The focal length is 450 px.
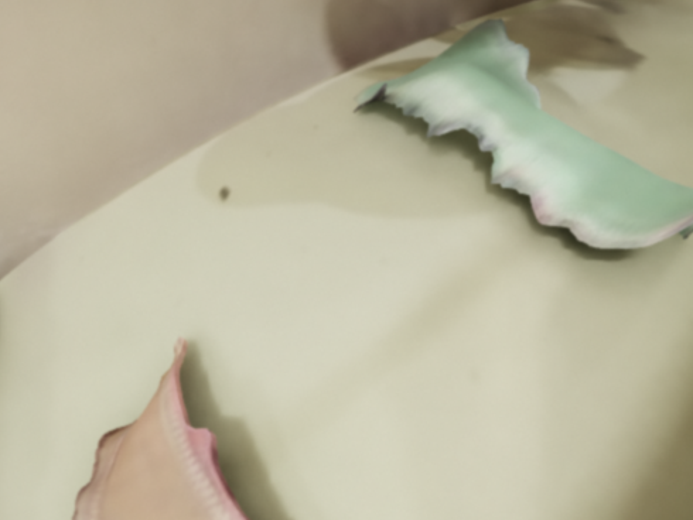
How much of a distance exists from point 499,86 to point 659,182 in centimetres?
5.8

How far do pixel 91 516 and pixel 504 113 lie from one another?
0.14 m

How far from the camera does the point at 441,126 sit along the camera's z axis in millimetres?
133

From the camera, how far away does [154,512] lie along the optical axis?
6.9 centimetres

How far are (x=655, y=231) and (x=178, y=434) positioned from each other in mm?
109

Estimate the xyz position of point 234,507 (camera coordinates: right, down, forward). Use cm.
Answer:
(-2.0, 4.0, 6.5)

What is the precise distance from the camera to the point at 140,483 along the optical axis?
74 mm

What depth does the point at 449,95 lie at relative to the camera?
0.13 meters

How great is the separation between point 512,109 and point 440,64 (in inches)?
2.04

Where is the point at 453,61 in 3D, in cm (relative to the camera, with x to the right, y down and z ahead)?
(3.9, -7.6, 15.5)

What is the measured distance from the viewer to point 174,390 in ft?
0.28

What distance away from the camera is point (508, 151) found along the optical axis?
0.12 m

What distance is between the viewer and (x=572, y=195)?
0.10 m

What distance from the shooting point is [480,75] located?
0.13 meters

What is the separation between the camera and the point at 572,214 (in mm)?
102

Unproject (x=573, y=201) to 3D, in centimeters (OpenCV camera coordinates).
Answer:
(5.7, -1.5, 10.3)

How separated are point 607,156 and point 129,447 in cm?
13.6
